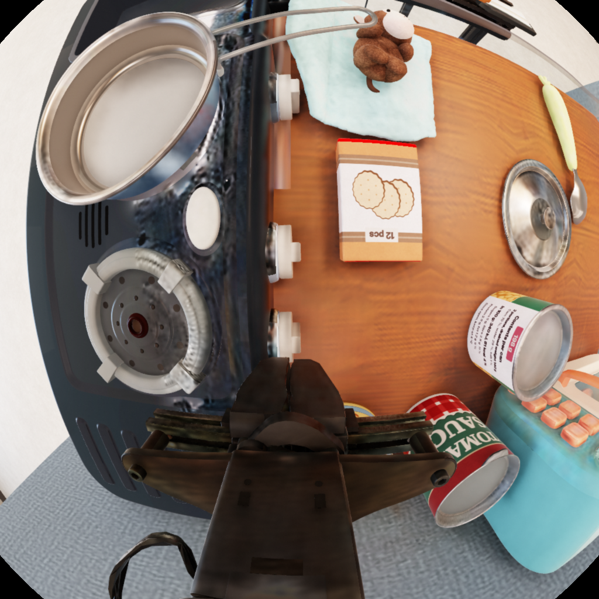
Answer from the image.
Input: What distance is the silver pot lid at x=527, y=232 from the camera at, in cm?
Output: 15.5 centimeters
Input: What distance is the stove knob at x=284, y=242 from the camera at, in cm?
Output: 13.1 centimeters
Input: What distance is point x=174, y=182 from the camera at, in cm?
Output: 11.5 centimeters
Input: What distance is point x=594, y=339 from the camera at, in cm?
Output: 17.9 centimeters
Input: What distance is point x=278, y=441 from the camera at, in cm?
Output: 6.8 centimeters
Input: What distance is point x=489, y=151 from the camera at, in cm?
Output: 14.8 centimeters
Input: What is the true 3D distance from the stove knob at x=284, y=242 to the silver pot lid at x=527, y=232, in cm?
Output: 18.9 centimeters
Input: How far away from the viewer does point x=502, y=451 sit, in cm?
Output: 10.2 centimeters
